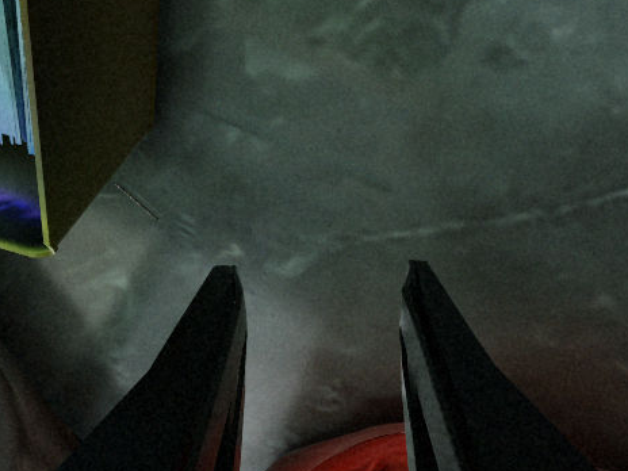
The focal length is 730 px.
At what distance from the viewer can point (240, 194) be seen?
0.240m

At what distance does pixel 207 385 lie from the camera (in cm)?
10.5

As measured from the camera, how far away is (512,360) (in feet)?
0.868

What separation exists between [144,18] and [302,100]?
0.049 m

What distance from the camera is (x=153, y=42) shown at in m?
0.201

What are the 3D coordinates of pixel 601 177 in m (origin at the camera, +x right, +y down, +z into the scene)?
(0.081, -0.016, 0.204)

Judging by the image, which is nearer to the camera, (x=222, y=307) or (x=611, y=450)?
(x=222, y=307)

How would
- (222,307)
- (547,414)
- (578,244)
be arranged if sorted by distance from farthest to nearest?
(547,414) → (578,244) → (222,307)

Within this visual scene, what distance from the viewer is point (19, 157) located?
0.693 feet

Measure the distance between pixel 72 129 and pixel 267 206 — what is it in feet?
0.266

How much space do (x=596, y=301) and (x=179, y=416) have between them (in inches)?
7.00

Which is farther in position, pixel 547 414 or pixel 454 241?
pixel 547 414

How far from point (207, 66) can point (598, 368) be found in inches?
6.64

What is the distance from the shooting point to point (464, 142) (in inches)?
8.12

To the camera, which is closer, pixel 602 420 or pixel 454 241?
pixel 454 241

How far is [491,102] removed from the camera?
0.196 metres

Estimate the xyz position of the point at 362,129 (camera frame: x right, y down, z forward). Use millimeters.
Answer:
(14, -31, 211)

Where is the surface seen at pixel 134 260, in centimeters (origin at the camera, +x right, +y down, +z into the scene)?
(-6.7, 0.9, 27.4)

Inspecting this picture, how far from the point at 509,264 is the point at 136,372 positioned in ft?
0.578

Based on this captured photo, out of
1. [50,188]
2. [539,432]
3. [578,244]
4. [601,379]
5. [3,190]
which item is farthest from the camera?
[601,379]

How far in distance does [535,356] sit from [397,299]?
0.054 meters

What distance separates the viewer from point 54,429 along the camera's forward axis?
13.75 inches

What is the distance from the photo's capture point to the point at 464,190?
0.714ft
